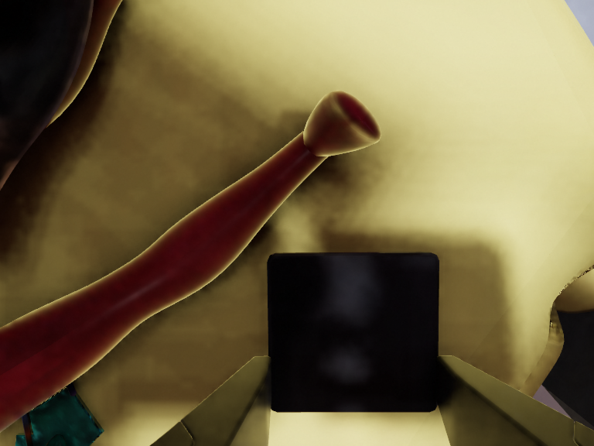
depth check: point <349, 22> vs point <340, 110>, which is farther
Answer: point <349, 22>
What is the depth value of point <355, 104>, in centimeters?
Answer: about 9.2 cm
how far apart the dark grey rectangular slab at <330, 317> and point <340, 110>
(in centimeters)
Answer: about 4.9 cm
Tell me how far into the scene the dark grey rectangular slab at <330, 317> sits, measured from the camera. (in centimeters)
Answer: about 10.3 cm
